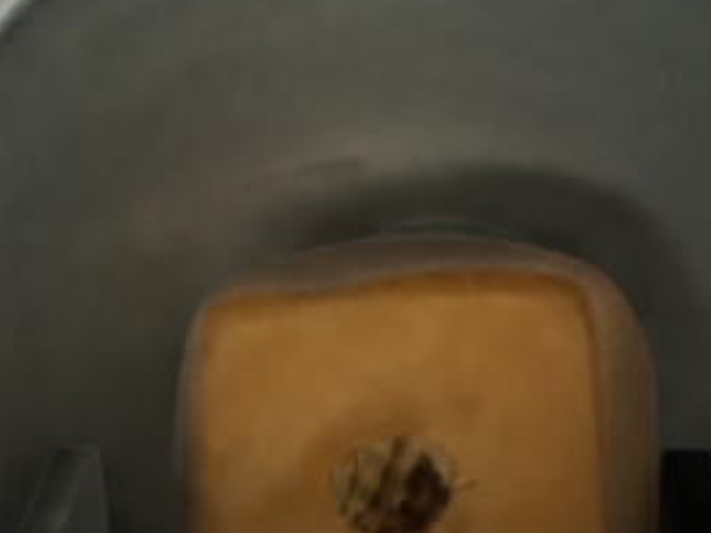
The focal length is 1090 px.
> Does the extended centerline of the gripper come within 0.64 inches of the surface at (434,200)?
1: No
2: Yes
1
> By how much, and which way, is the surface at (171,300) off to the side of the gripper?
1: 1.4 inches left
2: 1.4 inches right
1
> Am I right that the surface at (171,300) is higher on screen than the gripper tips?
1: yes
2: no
1
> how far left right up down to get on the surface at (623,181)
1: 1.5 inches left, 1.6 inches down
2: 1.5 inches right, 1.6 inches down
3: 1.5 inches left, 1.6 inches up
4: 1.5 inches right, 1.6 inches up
4
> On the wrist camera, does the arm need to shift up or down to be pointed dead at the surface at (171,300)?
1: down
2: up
2
